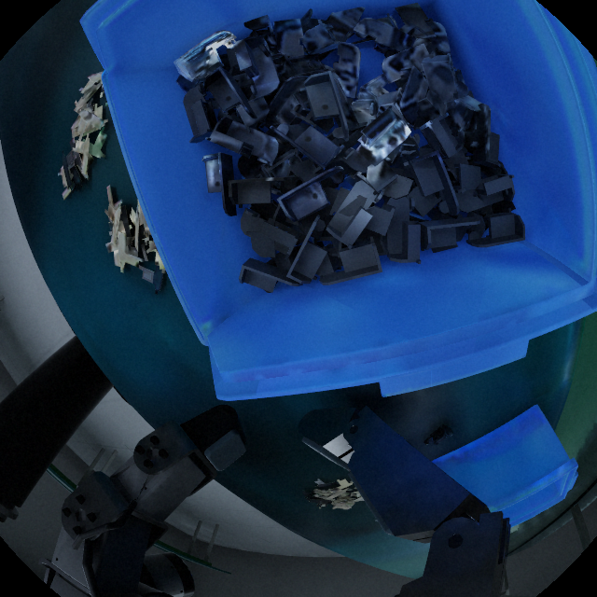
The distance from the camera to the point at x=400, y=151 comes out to 7.2 cm.
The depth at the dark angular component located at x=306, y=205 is 8.2 cm.
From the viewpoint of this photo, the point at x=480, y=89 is 5.7 cm away.
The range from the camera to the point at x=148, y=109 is 6.6 cm.
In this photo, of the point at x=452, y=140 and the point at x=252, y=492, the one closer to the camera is the point at x=452, y=140.
